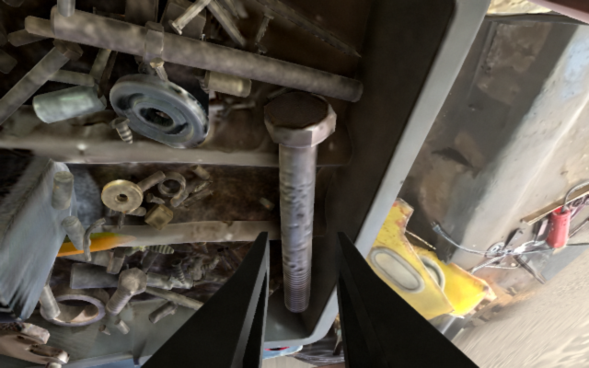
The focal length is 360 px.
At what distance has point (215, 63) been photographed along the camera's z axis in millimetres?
117

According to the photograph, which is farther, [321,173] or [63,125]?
[321,173]

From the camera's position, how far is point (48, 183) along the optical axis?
13.3 cm

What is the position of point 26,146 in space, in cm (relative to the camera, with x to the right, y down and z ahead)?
(-9.5, -1.3, 12.8)

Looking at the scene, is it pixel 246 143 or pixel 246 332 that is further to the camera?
pixel 246 143

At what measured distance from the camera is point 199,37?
0.118m

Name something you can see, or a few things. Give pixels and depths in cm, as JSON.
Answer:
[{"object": "long metal rod", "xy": [193, 52], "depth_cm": 11.3}, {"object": "long rusty bolt", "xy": [299, 137], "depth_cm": 12.7}, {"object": "grey metal disc", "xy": [144, 92], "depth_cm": 11.5}, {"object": "orange pencil", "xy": [99, 240], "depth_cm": 15.8}]

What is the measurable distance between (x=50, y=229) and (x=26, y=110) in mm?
45

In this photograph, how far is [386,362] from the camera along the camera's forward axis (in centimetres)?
7.7

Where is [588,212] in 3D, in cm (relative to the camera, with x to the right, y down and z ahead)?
(132.8, 13.1, 163.2)

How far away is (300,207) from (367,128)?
44 millimetres

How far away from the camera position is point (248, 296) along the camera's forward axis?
0.325 ft

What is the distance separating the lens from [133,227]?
16.4cm

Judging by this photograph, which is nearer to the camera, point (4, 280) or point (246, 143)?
point (4, 280)

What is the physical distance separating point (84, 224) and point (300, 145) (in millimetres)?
104

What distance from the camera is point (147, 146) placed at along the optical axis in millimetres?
138

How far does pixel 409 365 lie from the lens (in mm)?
75

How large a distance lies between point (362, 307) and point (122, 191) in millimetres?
98
